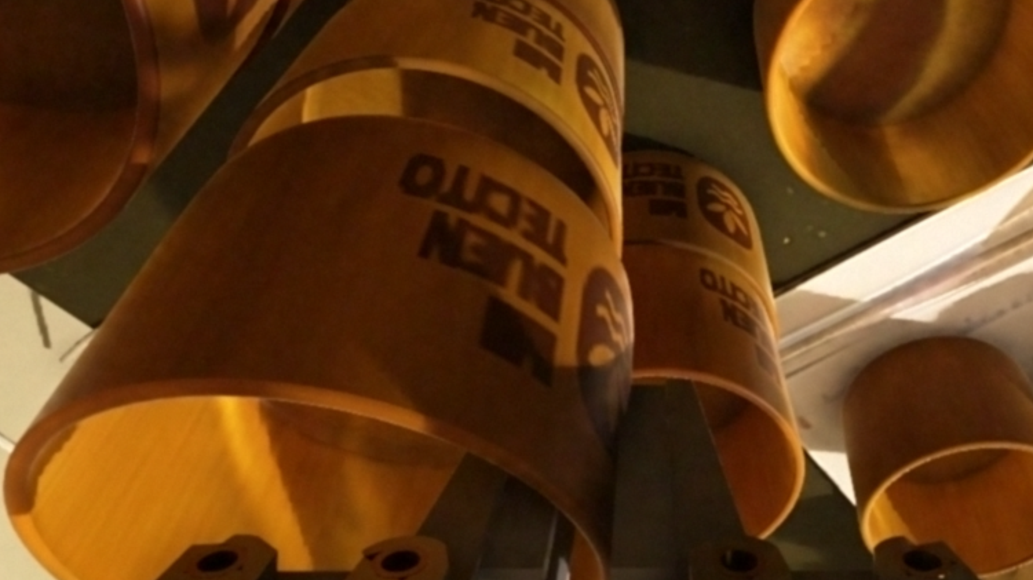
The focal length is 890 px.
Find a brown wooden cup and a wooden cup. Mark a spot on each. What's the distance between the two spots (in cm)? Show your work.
Brown wooden cup: at (930, 474), depth ~ 39.1 cm
Wooden cup: at (911, 33), depth ~ 28.0 cm
Offset in the image plane ~ 17.1 cm
Depth offset = 39.1 - 28.0 = 11.1 cm
Distance = sqrt(offset in the image plane**2 + depth offset**2) = sqrt(17.1**2 + 11.1**2) = 20.4 cm
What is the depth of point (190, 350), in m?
0.106
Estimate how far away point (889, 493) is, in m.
0.381
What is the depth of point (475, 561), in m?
0.102
